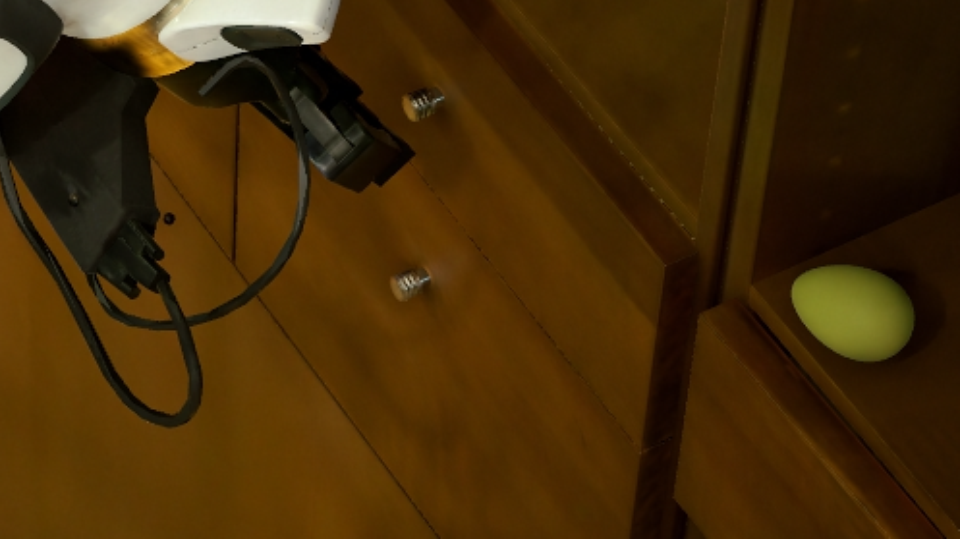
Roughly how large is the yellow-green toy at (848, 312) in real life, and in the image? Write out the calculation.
Real size ≈ 4.8 cm
Opposite edges: (796, 312), (913, 312)
Size in pixels = 913 − 796 = 117 px
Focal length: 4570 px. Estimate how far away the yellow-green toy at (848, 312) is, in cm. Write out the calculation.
Depth = focal length × real size / size in pixels = 4570 × 4.8 / 117 = 187.5 cm
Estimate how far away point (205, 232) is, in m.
2.376
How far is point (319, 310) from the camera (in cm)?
227.3
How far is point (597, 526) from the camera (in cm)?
206.3
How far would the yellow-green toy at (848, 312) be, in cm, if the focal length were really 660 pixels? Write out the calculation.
Depth = focal length × real size / size in pixels = 660 × 4.8 / 117 = 27.1 cm
